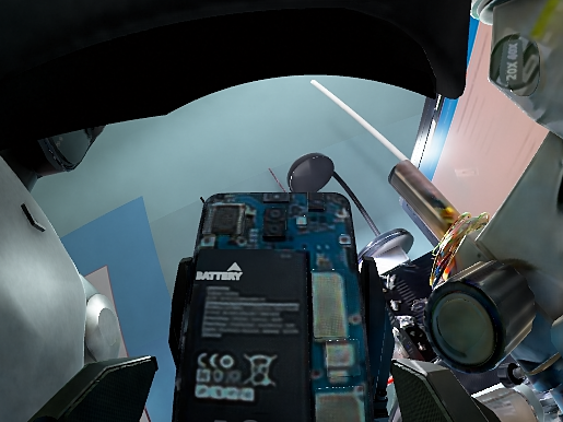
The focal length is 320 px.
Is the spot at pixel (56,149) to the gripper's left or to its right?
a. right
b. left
b
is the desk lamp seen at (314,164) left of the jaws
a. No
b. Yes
a
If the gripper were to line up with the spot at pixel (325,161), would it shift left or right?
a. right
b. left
a
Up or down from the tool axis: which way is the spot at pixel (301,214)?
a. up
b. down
a
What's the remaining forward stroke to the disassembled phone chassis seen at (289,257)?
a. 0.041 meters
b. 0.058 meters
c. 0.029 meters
a
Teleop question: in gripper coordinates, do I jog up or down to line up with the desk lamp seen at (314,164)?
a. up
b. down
a
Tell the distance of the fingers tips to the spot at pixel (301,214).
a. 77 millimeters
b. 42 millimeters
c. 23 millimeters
a
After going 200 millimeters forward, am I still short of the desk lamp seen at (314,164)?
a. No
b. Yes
b
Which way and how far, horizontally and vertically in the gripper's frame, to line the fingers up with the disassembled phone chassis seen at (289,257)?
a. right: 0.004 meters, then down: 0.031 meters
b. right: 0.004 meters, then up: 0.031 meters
b
